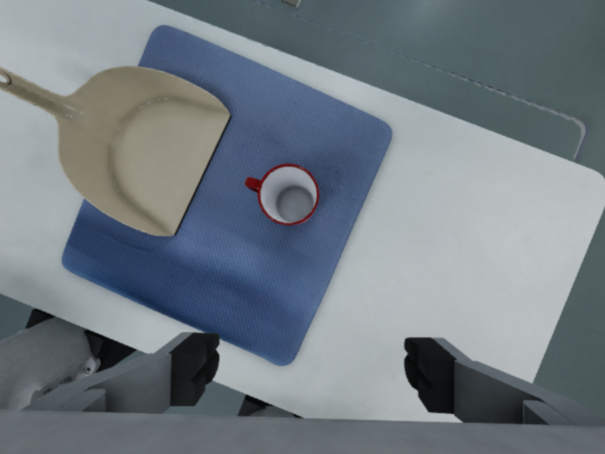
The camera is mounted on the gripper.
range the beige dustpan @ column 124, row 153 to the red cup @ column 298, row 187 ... 29 centimetres.
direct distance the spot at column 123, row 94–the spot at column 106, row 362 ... 60 centimetres.
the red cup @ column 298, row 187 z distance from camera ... 31 centimetres.
